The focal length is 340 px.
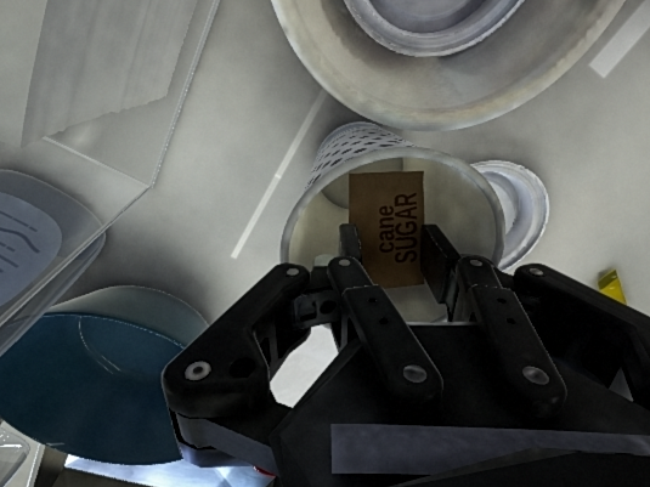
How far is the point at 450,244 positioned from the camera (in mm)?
142

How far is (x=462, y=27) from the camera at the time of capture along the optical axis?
0.169 m

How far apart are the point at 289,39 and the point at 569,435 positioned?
162mm

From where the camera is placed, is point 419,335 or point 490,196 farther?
point 490,196

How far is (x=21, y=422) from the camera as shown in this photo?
0.268 m

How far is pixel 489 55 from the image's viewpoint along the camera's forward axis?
0.184 m

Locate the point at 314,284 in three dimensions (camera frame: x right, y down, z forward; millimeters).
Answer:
(-4, 14, 119)

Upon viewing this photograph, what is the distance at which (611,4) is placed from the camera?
14.5 centimetres

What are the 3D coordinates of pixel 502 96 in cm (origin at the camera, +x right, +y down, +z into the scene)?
(8.4, -7.0, 16.5)

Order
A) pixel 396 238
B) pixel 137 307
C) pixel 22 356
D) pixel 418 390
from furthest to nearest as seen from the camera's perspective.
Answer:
pixel 22 356 → pixel 137 307 → pixel 396 238 → pixel 418 390

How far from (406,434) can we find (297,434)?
2.1 cm

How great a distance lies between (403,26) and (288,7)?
0.069m

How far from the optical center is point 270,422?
75mm

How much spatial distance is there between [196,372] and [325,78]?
0.134 meters

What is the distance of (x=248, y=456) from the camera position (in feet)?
0.244

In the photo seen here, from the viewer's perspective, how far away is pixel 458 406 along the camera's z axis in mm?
71

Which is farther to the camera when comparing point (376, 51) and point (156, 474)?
point (156, 474)

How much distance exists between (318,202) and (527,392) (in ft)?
0.554

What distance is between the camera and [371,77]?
0.589 feet

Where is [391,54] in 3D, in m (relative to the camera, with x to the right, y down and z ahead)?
(0.038, -0.107, 0.196)

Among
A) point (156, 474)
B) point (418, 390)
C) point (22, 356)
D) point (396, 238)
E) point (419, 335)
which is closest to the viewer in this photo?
point (418, 390)

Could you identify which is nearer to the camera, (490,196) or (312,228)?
(490,196)
